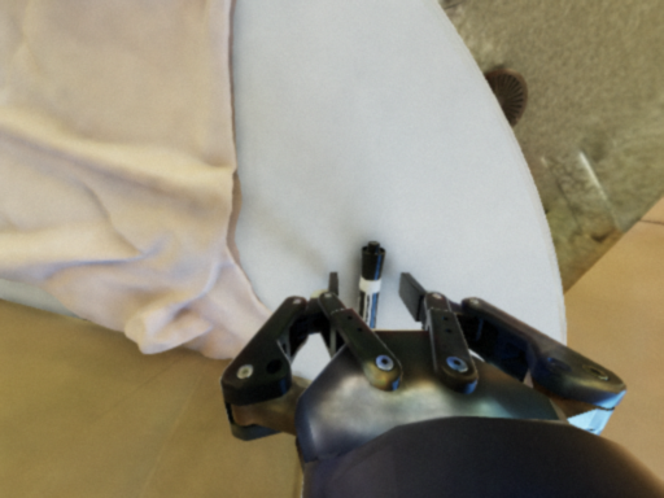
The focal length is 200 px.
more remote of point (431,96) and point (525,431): point (431,96)
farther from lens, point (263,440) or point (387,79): point (263,440)
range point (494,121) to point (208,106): 19 cm
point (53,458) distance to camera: 11 cm
